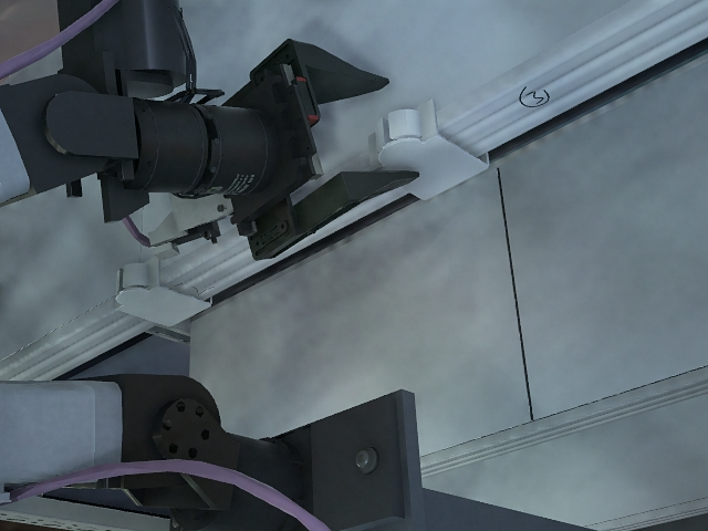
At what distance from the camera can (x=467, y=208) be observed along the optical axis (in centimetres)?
147.6

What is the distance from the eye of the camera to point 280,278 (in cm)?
173.0

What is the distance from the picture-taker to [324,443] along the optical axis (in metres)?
0.643

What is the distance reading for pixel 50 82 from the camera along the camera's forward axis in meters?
0.551

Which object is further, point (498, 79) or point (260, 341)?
point (260, 341)

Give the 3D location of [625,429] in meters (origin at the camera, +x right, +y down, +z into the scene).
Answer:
(0.486, 0.294, 1.821)

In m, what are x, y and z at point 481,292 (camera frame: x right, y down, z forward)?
(0.176, 0.037, 1.407)

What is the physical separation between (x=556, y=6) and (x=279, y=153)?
200mm

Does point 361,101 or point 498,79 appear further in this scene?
point 361,101

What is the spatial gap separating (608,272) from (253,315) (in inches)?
27.07

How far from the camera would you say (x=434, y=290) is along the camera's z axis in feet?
4.829

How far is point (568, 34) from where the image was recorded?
63.0 centimetres

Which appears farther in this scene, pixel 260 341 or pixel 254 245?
pixel 260 341

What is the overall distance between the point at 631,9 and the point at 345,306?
103.1 cm

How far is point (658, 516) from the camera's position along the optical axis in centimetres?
172.8

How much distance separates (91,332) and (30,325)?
0.309 ft

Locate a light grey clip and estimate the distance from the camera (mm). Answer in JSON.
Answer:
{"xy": [420, 142], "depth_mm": 687}

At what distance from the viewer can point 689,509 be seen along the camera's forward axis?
1.694 meters
